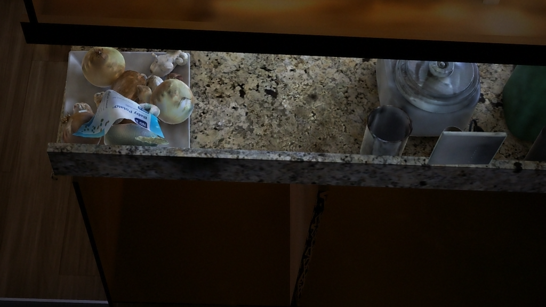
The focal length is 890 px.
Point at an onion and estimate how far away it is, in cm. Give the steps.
Pixel: (174, 107)
Opposite edges: (161, 82), (184, 120)
Size in pixels = sqrt((184 - 161)^2 + (120 - 82)^2) = 44 px
True size: about 9.3 cm
Distance from the camera = focal length * true size / size in pixels = 890 * 9.3 / 44 = 188.1 cm
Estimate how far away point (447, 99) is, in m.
1.839
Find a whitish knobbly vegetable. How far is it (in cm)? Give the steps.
Pixel: (167, 59)
Opposite edges: (150, 65), (187, 61)
Size in pixels = sqrt((187 - 150)^2 + (65 - 61)^2) = 37 px
True size: about 8.2 cm
Distance from the camera = focal length * true size / size in pixels = 890 * 8.2 / 37 = 197.2 cm
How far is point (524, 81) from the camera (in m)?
1.899
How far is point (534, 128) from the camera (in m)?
1.947
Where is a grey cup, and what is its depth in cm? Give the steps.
Pixel: (385, 120)
Opposite edges: (366, 127), (408, 137)
Size in pixels = sqrt((408 - 366)^2 + (137 - 127)^2) = 43 px
True size: about 8.8 cm
Distance from the camera = focal length * true size / size in pixels = 890 * 8.8 / 43 = 182.1 cm
